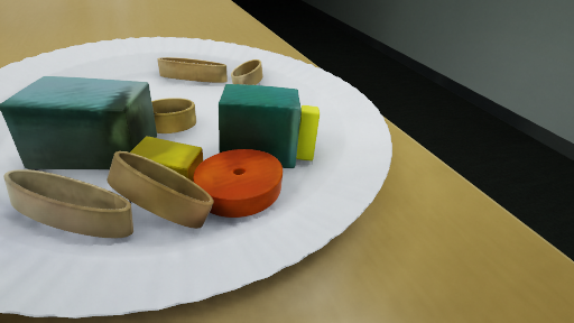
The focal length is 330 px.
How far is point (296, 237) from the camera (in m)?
0.107
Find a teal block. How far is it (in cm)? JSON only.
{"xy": [83, 121], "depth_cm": 13.3}
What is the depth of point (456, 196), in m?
0.159
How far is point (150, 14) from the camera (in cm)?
39.7
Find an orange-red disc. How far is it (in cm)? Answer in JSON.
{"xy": [222, 176], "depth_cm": 13.4}
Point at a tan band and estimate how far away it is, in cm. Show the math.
Location: (44, 187)
Edges: (6, 189), (132, 220)
Span in the image = √((132 − 6)² + (220 − 189)²) = 130 px
Real span ≈ 4.7 cm
Depth = focal length × real span / span in the image = 330 × 4.7 / 130 = 11.9 cm
